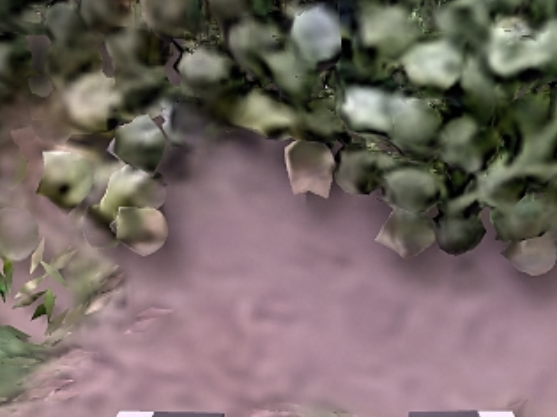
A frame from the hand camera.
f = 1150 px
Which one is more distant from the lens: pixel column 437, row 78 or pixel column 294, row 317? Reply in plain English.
My answer is pixel column 294, row 317.
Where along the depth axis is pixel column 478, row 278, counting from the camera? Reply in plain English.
Looks like 0.275 meters.
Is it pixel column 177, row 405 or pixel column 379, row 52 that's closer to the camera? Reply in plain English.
Pixel column 379, row 52, it seems.
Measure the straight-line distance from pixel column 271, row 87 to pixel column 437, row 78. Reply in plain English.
I get 0.046 meters.
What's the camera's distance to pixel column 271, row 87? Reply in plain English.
About 0.267 meters.
